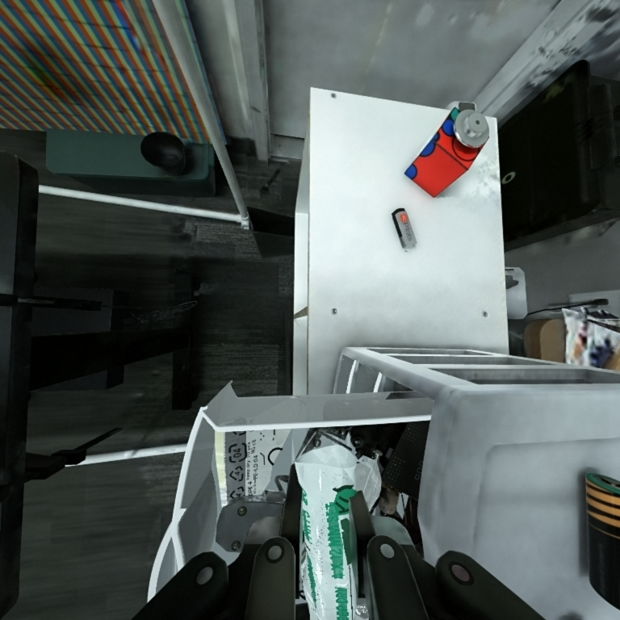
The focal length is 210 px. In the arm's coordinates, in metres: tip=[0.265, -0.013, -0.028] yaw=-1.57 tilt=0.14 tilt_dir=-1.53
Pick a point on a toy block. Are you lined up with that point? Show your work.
Toy block: at (438, 172)
Where the gripper would land: (311, 442)
Offset right in the image ≈ 0.176 m
Offset up in the image ≈ 0.275 m
Image right, in the arm's axes = (cos(yaw), sin(yaw)) = (cos(-1.57), sin(-1.57)) = (0.001, -1.000)
Image up, in the arm's axes = (-sin(yaw), cos(yaw)) = (1.000, 0.001)
Move = offset right × image right + offset up × image up = 0.176 × (0.001, -1.000) + 0.275 × (1.000, 0.001) = (0.275, -0.176) m
New position = tip + move = (0.265, -0.013) + (0.275, -0.176) = (0.540, -0.189) m
Distance to move = √(0.275² + (-0.176)²) = 0.326 m
Lined up (within 0.02 m)? 0.326 ≥ 0.02, so no
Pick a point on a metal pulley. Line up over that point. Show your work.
Metal pulley: at (468, 125)
Where the gripper would land: (311, 442)
Offset right in the image ≈ 0.178 m
Offset up in the image ≈ 0.297 m
Image right, in the arm's axes = (cos(yaw), sin(yaw)) = (cos(-1.57), sin(-1.57)) = (0.001, -1.000)
Image up, in the arm's axes = (-sin(yaw), cos(yaw)) = (1.000, 0.001)
Move = offset right × image right + offset up × image up = 0.178 × (0.001, -1.000) + 0.297 × (1.000, 0.001) = (0.297, -0.178) m
New position = tip + move = (0.265, -0.013) + (0.297, -0.178) = (0.562, -0.191) m
Distance to move = √(0.297² + (-0.178)²) = 0.346 m
Lined up before the move (within 0.02 m)? 0.346 ≥ 0.02, so no
